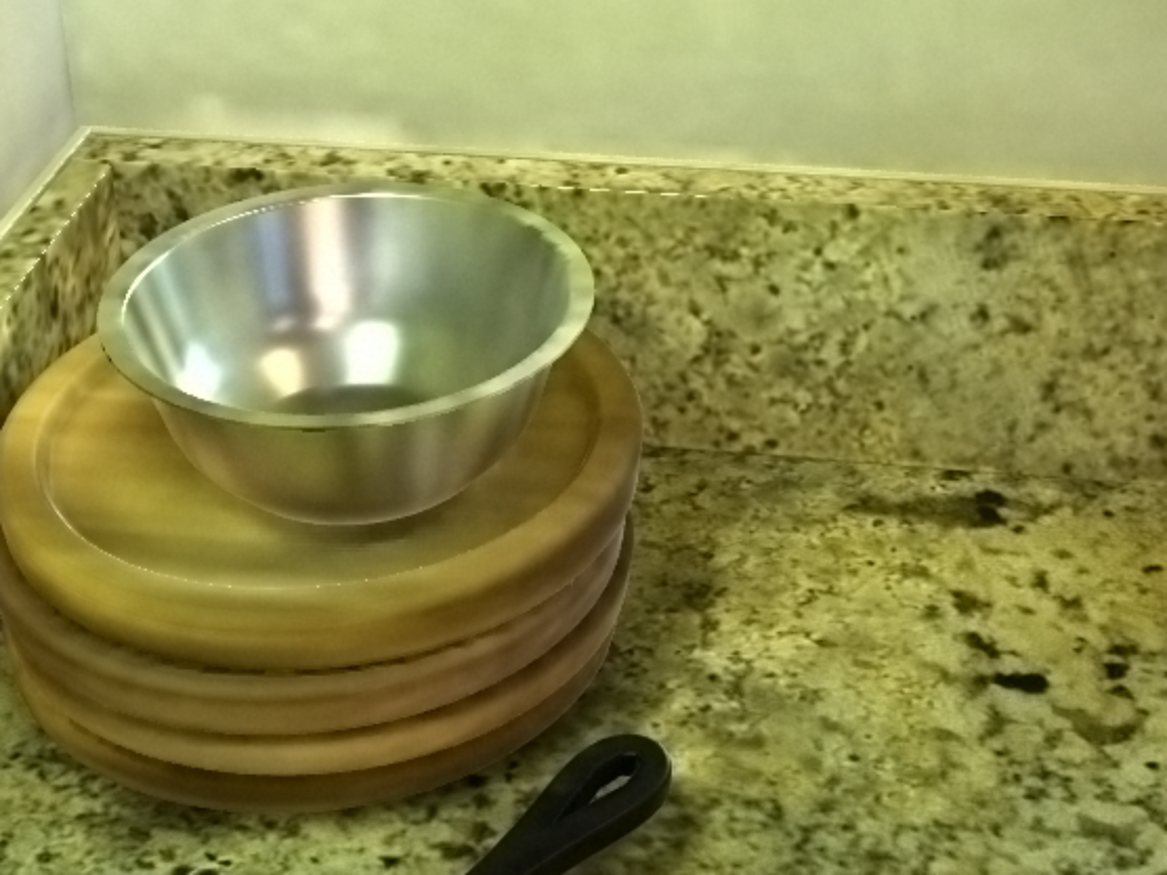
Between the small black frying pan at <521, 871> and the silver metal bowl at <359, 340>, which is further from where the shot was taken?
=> the silver metal bowl
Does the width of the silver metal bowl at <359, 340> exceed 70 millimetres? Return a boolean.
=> true
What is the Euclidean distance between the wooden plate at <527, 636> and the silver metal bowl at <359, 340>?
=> 119 millimetres
